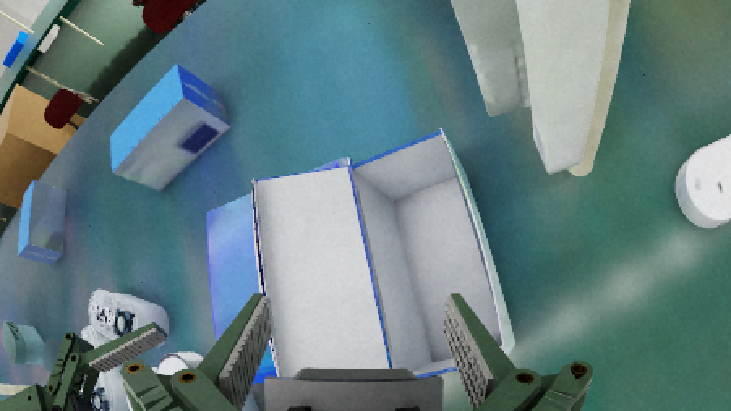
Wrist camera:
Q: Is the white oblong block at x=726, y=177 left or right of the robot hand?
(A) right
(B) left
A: (A) right
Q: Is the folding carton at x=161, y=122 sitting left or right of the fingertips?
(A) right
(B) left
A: (B) left
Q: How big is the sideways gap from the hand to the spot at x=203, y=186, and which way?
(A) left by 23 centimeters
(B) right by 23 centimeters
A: (A) left by 23 centimeters
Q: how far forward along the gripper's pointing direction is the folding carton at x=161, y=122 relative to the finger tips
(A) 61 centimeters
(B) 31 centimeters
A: (B) 31 centimeters
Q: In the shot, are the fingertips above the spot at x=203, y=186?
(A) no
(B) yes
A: (A) no
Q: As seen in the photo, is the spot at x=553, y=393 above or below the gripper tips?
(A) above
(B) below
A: (B) below
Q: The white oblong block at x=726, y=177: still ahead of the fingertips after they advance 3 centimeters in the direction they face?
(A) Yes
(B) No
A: (A) Yes
